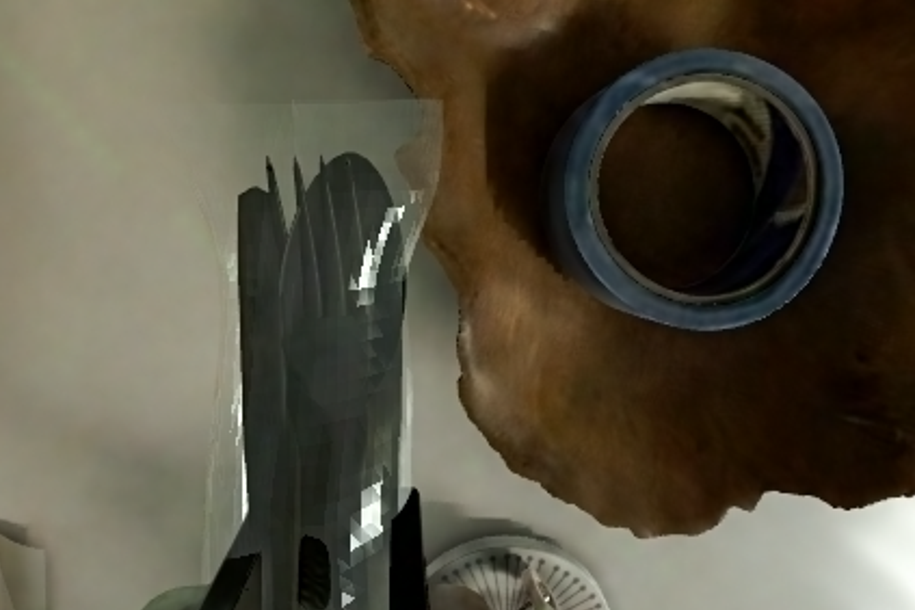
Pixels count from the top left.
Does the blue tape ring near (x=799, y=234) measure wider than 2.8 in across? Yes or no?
Yes.
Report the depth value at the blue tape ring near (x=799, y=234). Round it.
About 6 in.
